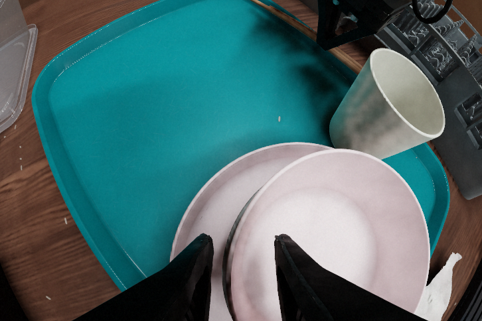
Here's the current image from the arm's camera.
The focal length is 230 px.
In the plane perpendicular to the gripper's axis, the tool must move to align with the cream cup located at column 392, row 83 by 5.1in to the right and 2.7in up.
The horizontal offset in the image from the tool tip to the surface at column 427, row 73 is 8.7in to the right.
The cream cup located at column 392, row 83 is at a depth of 6.6in.
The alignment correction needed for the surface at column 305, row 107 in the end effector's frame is 2.2in to the right and 1.5in up.
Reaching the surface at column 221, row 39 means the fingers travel 1.0in to the left, 4.2in up and 7.1in forward.
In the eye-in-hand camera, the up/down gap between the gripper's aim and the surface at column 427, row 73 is 3.4in up.
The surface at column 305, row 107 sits 8.2in from the camera.
